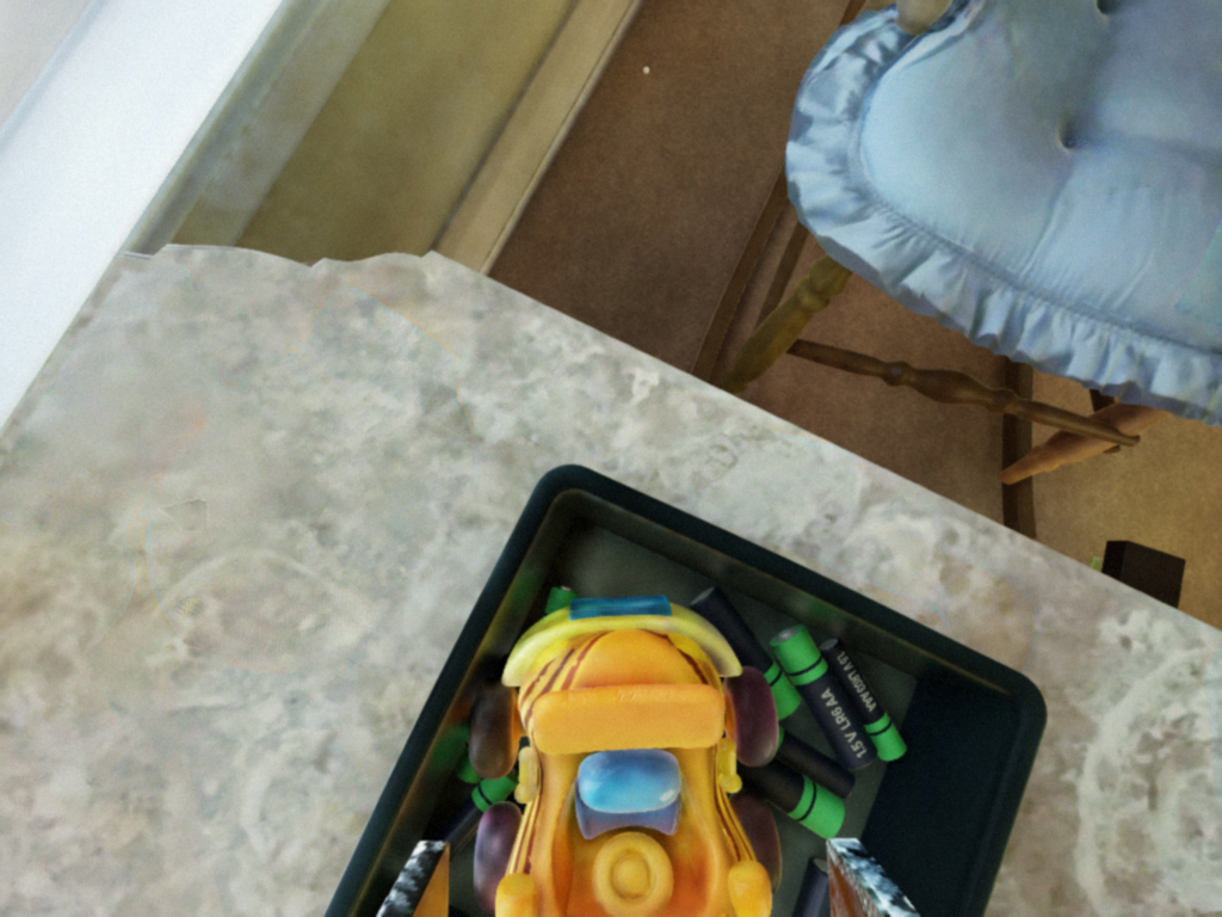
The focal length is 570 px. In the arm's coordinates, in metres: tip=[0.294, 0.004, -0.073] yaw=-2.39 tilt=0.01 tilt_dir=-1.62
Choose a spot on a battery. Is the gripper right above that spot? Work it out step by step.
Battery: at (876, 731)
Spot straight below the gripper: (633, 819)
Offset right in the picture ≈ 0.089 m
Offset up in the picture ≈ 0.011 m
Picture right, in the arm's axes = (cos(yaw), sin(yaw)) = (cos(-2.39), sin(-2.39)) = (-0.731, -0.683)
Picture up, in the arm's axes = (-sin(yaw), cos(yaw)) = (0.683, -0.731)
Move = offset right × picture right + offset up × picture up = 0.089 × (-0.731, -0.683) + 0.011 × (0.683, -0.731) = (-0.058, -0.069) m
Target = tip + move = (0.294, 0.004) + (-0.058, -0.069) = (0.236, -0.065) m
Length of the move = √((-0.058)² + (-0.069)²) = 0.090 m
Lined up (within 0.02 m)? 0.090 ≥ 0.02, so no
